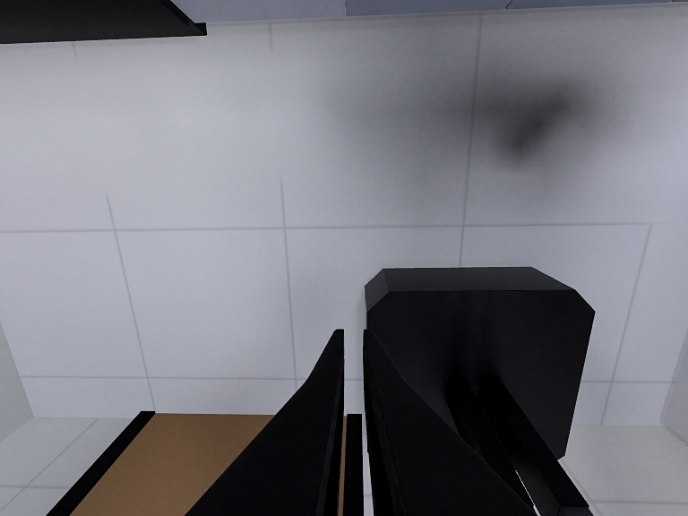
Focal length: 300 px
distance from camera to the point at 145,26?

~0.789 m

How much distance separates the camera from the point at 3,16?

~0.728 m

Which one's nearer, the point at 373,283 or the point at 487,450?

the point at 487,450

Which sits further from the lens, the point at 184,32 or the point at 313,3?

the point at 184,32

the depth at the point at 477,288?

~0.818 m

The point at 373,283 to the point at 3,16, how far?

~1.155 m

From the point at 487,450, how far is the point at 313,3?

~1.086 m

